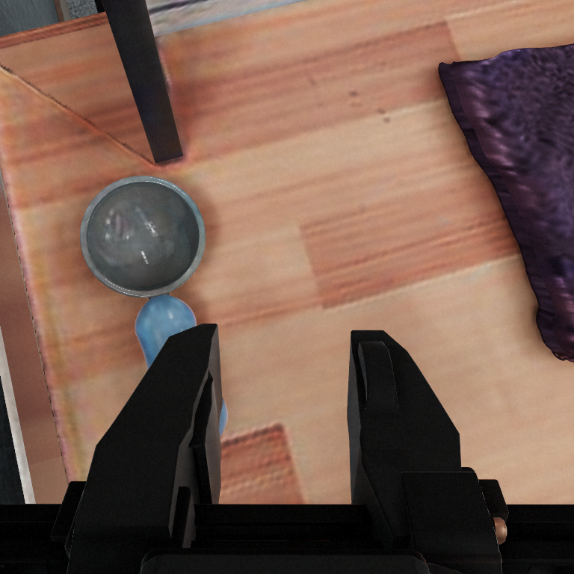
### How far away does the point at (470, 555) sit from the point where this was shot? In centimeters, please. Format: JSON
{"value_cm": 7.9}

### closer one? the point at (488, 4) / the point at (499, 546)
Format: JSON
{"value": "point at (499, 546)"}

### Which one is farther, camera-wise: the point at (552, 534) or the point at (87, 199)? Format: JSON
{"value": "point at (87, 199)"}

